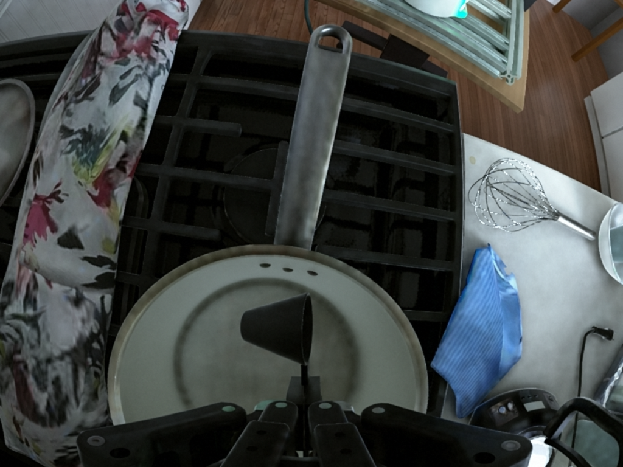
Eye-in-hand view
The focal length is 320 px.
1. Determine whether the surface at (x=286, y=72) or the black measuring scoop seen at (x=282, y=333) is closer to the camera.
black measuring scoop seen at (x=282, y=333)
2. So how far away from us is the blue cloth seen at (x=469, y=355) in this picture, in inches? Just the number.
11.3
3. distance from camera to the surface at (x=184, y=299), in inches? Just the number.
8.0
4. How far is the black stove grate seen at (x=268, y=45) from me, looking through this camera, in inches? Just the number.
11.9
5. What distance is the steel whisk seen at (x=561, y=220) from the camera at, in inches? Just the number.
13.3
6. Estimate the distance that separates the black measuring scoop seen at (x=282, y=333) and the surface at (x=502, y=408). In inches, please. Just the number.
12.8
